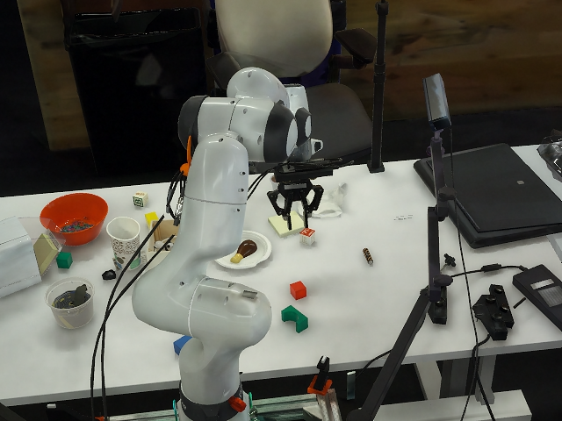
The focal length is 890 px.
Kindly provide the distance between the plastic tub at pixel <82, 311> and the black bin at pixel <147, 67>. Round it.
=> 1.8 m
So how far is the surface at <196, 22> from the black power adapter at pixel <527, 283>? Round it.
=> 2.0 m
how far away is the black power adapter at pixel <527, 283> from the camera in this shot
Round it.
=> 2.1 m
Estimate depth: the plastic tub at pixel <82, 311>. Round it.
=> 2.0 m
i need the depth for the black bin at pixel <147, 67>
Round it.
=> 3.6 m
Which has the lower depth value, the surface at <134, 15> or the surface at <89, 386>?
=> The surface at <89, 386>
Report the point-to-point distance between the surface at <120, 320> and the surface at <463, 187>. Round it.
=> 1.0 m
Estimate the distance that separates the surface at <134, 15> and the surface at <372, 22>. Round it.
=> 1.0 m
